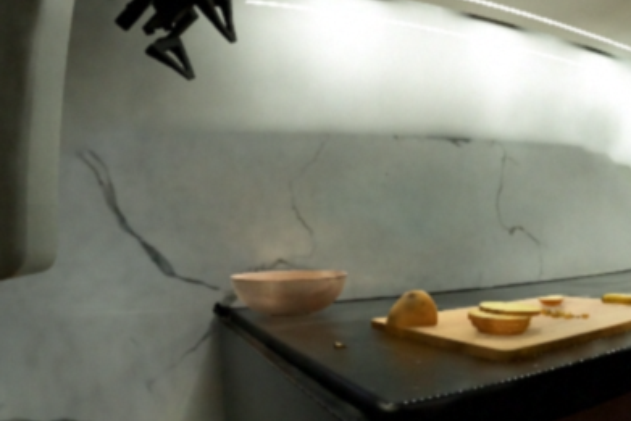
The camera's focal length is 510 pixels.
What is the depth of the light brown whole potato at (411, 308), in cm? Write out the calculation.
Physical size ≈ 5.2 cm
Edges: (390, 308), (437, 308)
Apparent size = 437 - 390 = 47 px
Depth = focal length * physical size / apparent size = 510 * 5.2 / 47 = 56.4 cm
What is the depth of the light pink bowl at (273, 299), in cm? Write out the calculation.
Physical size ≈ 14.7 cm
Edges: (235, 293), (340, 293)
Apparent size = 340 - 235 = 105 px
Depth = focal length * physical size / apparent size = 510 * 14.7 / 105 = 71.4 cm
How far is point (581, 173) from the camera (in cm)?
113.8
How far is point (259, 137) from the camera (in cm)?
84.2
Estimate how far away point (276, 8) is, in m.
0.866
